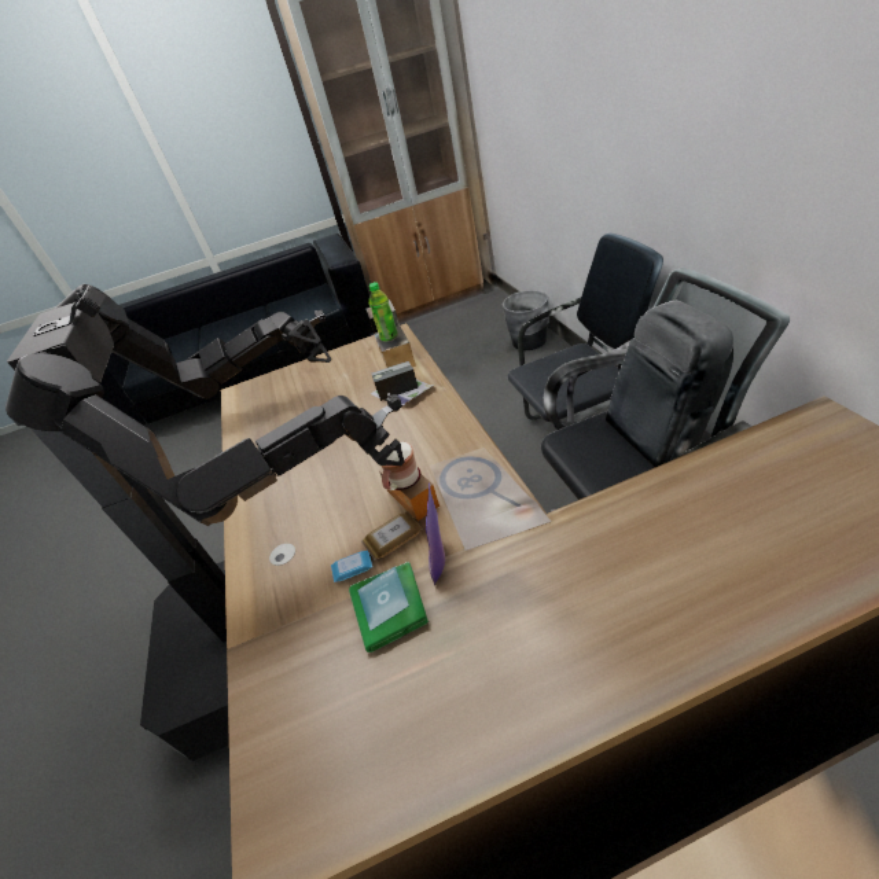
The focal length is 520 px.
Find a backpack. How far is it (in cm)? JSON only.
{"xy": [690, 363], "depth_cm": 148.7}
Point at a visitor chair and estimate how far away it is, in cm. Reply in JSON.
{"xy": [632, 291], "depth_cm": 203.4}
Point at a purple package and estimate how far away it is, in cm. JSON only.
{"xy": [433, 540], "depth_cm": 108.6}
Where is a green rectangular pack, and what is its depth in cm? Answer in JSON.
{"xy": [407, 625], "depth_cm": 104.1}
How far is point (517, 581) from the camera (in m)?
1.098
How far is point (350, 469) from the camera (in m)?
1.487
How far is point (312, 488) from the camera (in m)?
1.458
